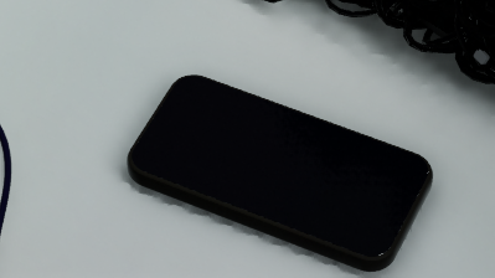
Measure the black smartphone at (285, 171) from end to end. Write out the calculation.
Physical span ≈ 14.0 cm
Opposite edges: (148, 119), (414, 221)
Apparent span = √((414 - 148)² + (221 - 119)²) = 285 px
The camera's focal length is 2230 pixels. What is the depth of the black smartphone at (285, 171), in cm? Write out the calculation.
Distance = focal length × physical span / apparent span = 2230 × 14.0 / 285 = 109.5 cm
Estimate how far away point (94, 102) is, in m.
1.13
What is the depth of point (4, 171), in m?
1.10
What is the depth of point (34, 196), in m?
1.09
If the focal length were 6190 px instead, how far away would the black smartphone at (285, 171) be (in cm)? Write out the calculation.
Distance = focal length × physical span / apparent span = 6190 × 14.0 / 285 = 304.1 cm
